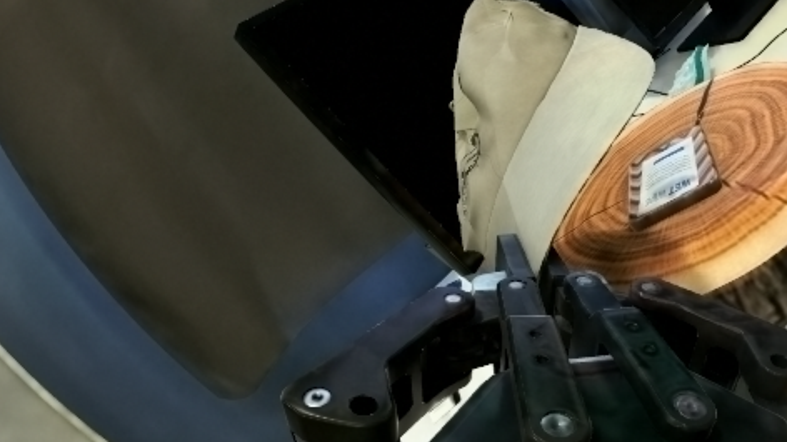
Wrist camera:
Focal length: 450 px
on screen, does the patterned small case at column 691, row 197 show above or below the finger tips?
above
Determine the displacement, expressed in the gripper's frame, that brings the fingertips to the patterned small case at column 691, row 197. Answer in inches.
6.1 inches to the right, then 0.8 inches down, then 5.0 inches forward
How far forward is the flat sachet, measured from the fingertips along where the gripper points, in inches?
about 6.2 inches
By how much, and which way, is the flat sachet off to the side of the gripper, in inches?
5.9 inches to the right
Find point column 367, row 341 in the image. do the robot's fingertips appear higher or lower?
higher
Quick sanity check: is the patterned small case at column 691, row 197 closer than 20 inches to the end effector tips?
yes
